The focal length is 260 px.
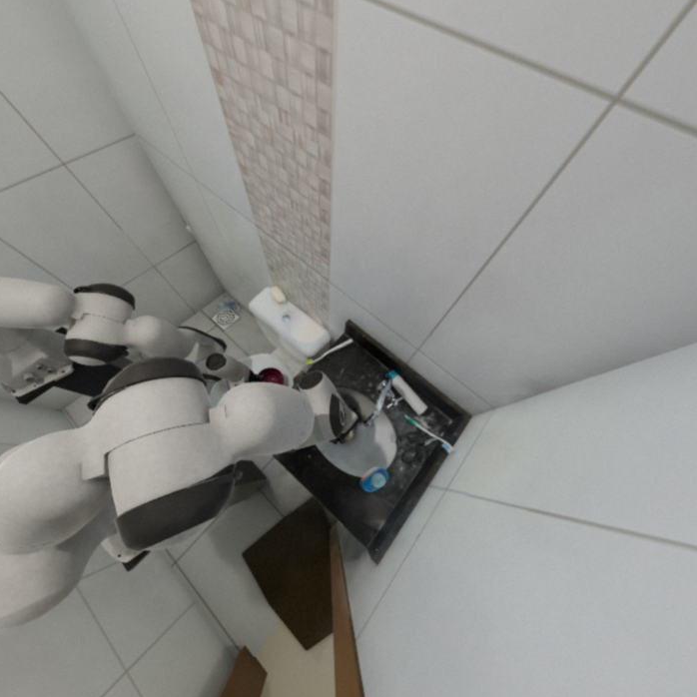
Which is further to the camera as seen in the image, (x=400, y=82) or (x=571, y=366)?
(x=571, y=366)

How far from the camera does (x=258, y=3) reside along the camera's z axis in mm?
389

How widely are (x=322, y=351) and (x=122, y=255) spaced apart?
45.42 inches

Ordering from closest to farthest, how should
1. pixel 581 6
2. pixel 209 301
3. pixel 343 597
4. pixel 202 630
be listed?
pixel 581 6
pixel 343 597
pixel 202 630
pixel 209 301

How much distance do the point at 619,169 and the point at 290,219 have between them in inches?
26.19

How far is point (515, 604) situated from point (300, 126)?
778mm

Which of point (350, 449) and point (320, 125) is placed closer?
point (320, 125)

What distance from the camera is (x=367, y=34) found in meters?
0.327

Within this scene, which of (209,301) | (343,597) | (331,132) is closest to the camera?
(331,132)

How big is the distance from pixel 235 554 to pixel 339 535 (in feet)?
2.042

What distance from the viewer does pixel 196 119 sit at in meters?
0.702

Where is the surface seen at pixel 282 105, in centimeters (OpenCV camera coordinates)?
(-12.6, -45.7, 48.5)

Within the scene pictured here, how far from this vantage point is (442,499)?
58.6 centimetres

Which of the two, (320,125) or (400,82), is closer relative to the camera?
(400,82)

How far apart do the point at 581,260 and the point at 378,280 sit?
388 millimetres

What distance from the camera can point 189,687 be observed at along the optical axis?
3.107ft

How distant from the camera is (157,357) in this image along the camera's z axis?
1.053 feet

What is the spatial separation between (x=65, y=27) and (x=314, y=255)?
1.054 m

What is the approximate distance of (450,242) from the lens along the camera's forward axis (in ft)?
1.466

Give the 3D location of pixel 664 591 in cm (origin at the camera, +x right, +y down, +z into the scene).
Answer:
(23.4, 18.1, 19.6)

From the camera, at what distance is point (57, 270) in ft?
3.755

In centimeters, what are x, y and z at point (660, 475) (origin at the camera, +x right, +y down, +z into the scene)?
(29.8, 12.2, 25.2)

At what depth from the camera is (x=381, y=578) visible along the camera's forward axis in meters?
0.569
